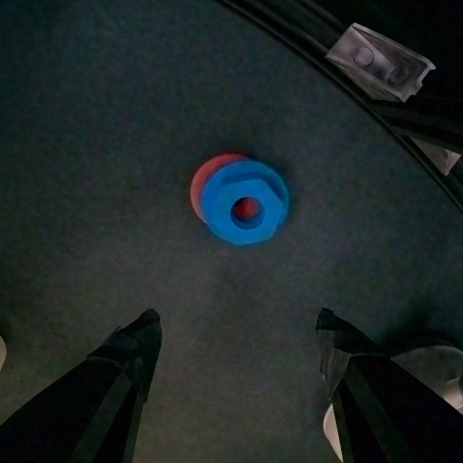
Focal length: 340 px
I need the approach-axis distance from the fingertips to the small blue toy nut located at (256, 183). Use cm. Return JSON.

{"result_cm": 3.0}

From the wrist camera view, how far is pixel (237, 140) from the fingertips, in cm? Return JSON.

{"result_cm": 7.9}

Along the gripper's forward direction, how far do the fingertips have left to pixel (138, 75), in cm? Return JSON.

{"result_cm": 7.6}

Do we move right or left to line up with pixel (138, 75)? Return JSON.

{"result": "left"}

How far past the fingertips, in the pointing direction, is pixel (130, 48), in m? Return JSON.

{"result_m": 0.078}

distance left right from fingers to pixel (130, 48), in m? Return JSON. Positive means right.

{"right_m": -0.045}

